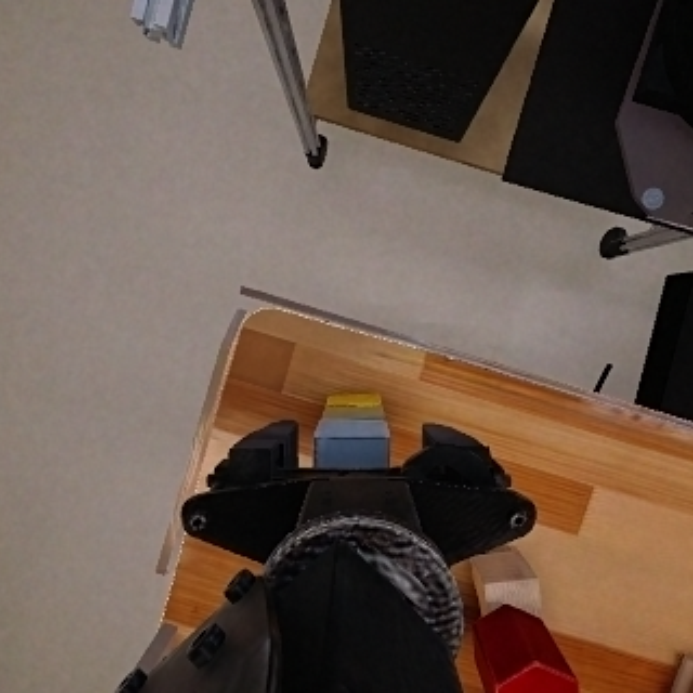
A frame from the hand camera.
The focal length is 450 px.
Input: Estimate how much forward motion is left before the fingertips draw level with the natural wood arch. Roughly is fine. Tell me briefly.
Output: 5 cm.
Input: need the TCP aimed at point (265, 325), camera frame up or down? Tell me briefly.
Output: Up, in its own frame.
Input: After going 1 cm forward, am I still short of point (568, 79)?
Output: Yes
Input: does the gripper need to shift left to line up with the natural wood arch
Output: No
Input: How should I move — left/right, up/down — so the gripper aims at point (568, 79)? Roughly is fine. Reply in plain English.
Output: Needs 10 cm to the right and 17 cm up to point at point (568, 79).
